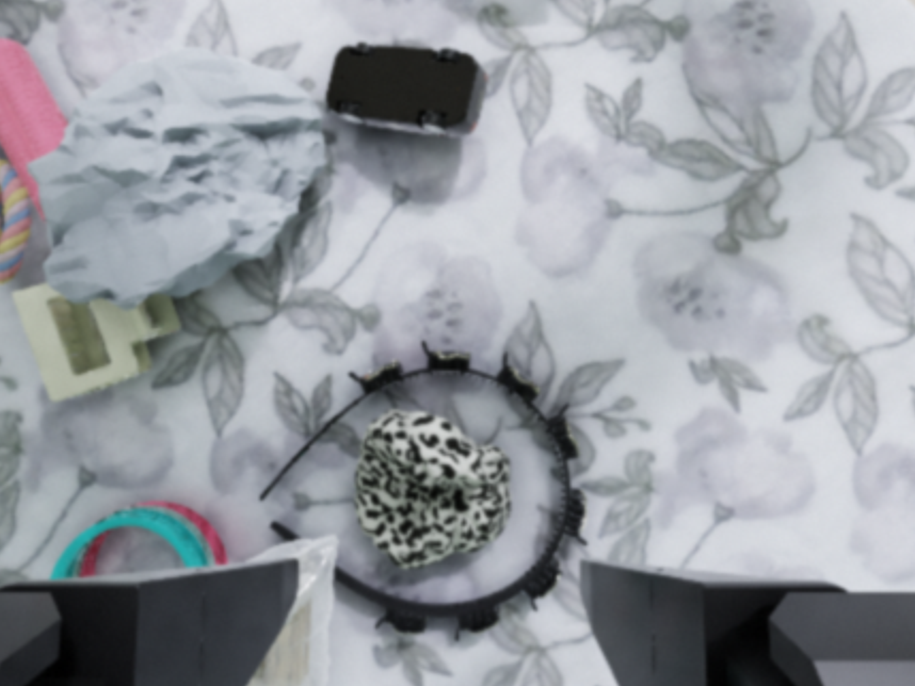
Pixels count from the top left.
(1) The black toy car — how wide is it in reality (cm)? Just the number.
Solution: 3.5
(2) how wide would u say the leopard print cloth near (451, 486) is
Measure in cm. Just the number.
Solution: 6.8
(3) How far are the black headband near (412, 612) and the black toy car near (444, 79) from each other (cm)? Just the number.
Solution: 23.3
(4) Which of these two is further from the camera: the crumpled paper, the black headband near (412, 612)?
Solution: black headband
